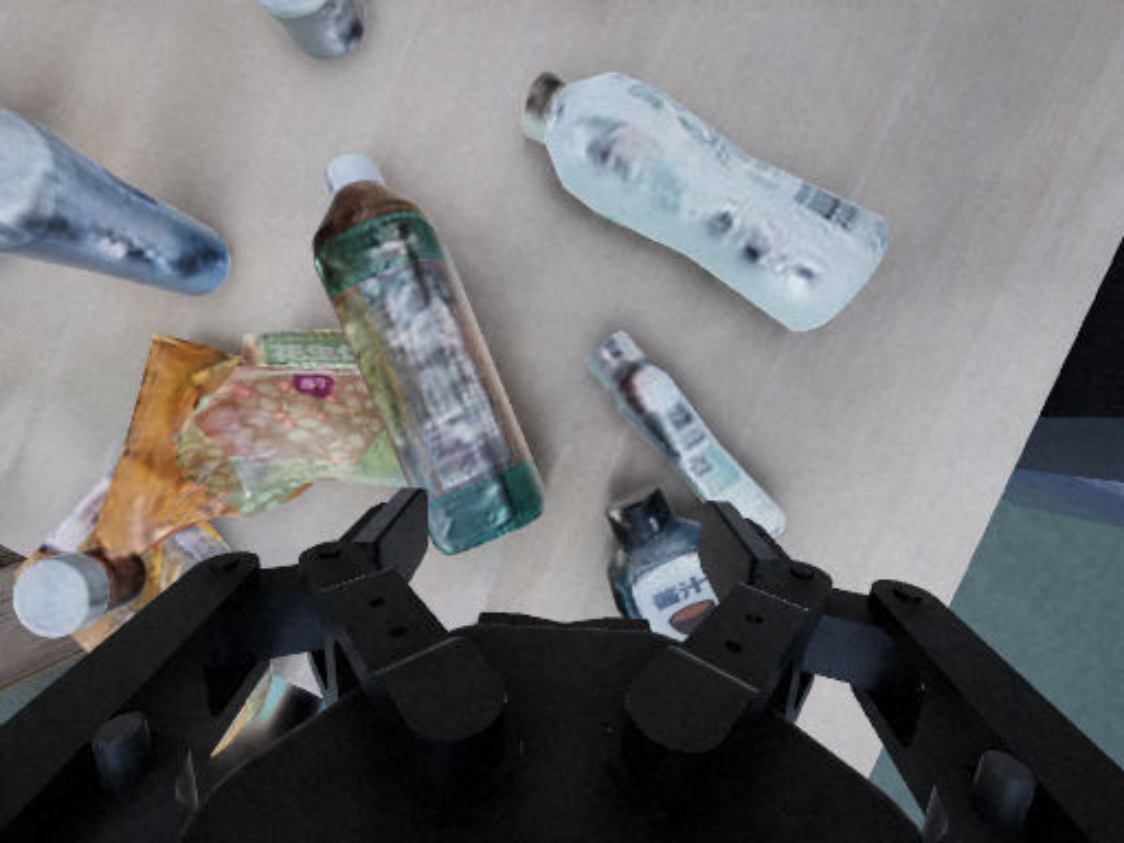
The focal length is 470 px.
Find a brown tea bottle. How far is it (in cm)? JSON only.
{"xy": [361, 271], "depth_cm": 22.3}
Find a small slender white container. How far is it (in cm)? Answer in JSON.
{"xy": [664, 416], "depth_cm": 25.4}
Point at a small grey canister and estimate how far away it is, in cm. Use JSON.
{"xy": [334, 25], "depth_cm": 26.5}
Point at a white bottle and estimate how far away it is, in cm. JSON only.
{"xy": [797, 264], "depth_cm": 22.1}
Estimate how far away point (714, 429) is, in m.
0.281
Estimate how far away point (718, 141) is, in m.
0.224
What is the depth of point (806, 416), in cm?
27.9
